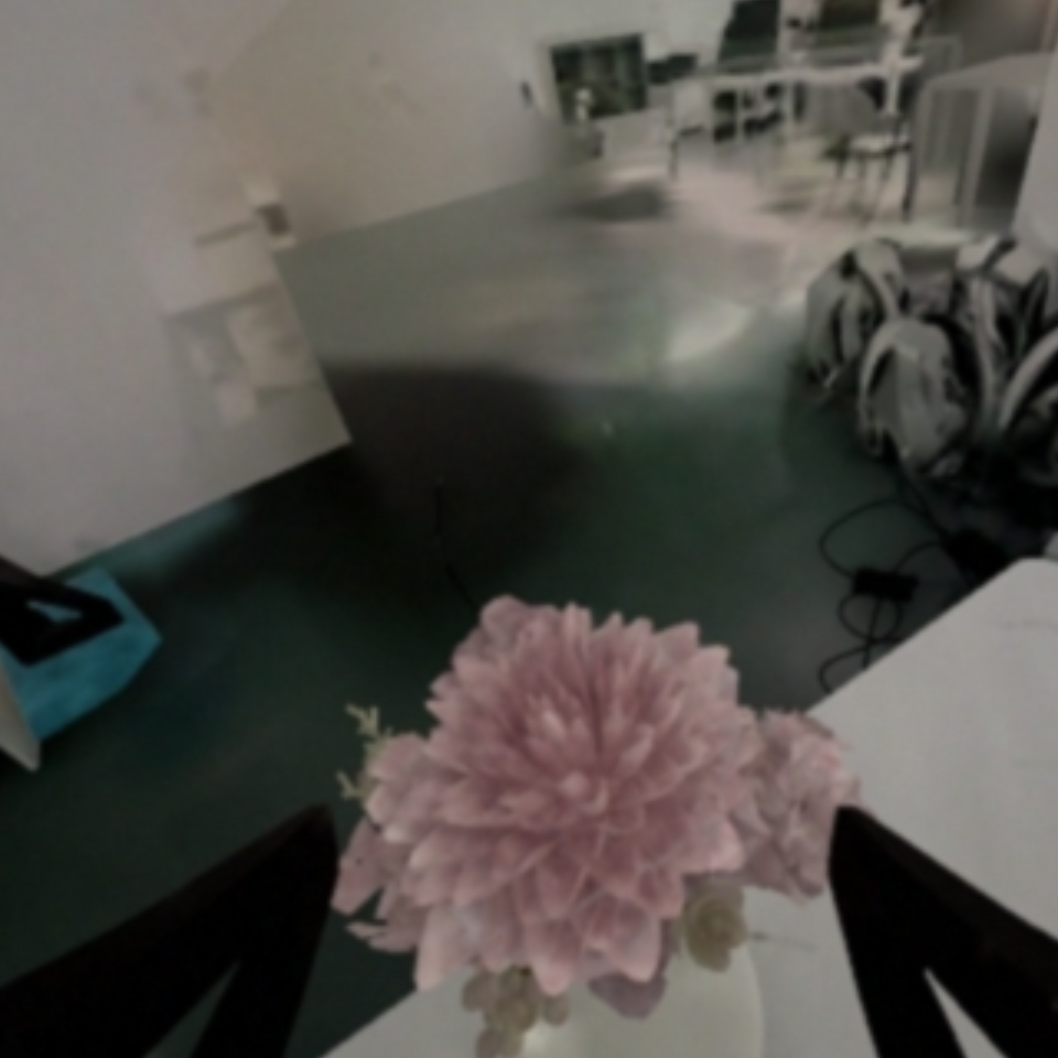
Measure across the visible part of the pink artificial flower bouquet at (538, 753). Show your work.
True size ≈ 8.2 cm
Opposite edges: (459, 644), (680, 948)
Size in pixels = √((680 − 459)² + (948 − 644)²) = 376 px
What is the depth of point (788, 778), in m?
0.16
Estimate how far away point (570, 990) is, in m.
0.19
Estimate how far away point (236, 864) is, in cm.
7.8
